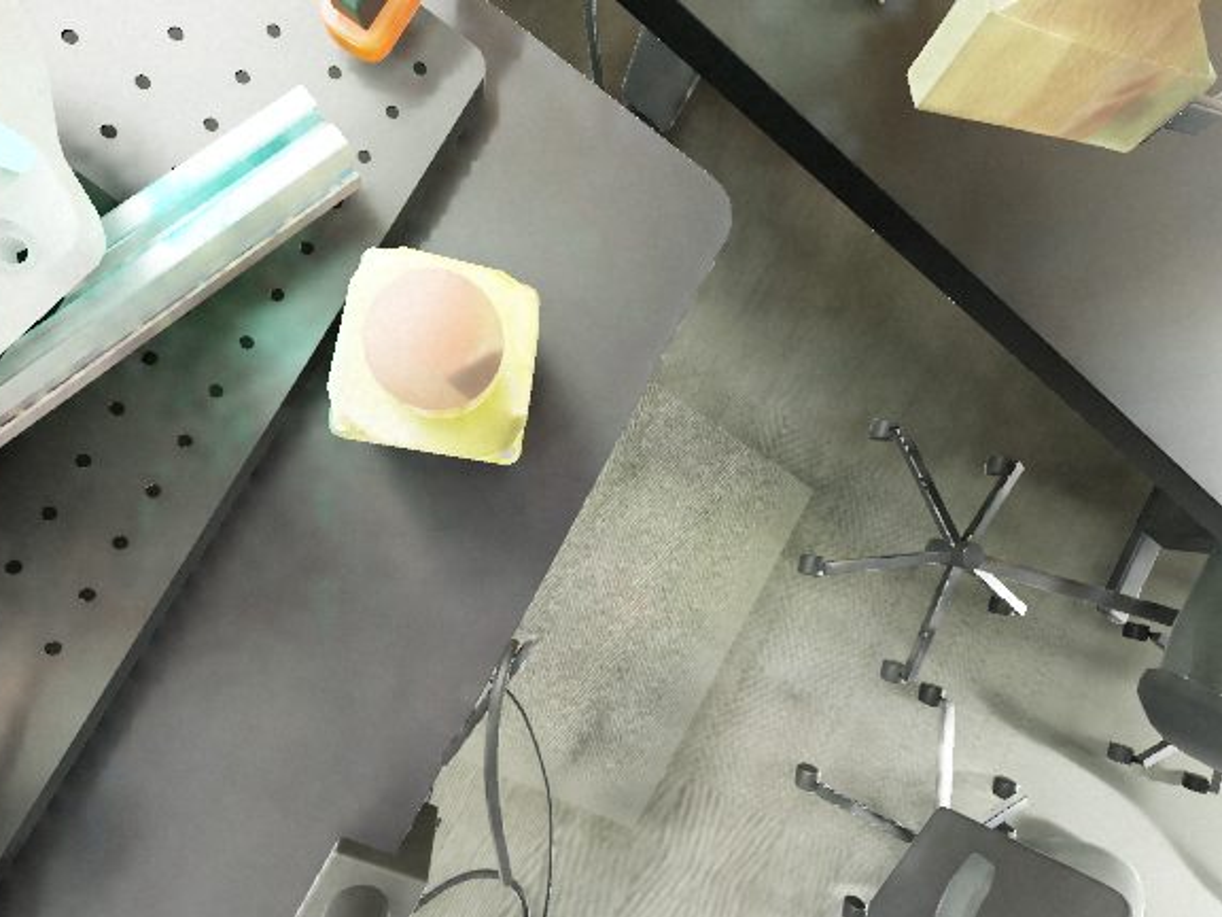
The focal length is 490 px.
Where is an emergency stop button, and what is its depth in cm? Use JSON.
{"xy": [433, 347], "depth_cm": 15.0}
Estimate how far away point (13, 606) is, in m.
0.200
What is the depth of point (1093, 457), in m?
1.412
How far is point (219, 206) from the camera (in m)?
0.182
